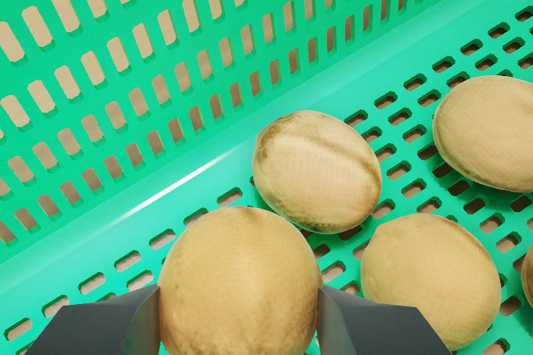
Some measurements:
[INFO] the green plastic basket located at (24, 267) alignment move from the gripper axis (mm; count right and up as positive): (-61, -11)
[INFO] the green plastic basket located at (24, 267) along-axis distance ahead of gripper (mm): 50
